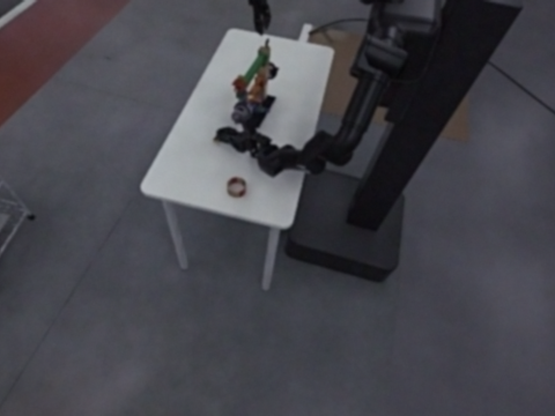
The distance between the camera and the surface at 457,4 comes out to 109 cm.
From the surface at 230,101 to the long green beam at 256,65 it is 28 cm.
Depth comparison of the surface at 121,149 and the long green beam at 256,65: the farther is the surface at 121,149.
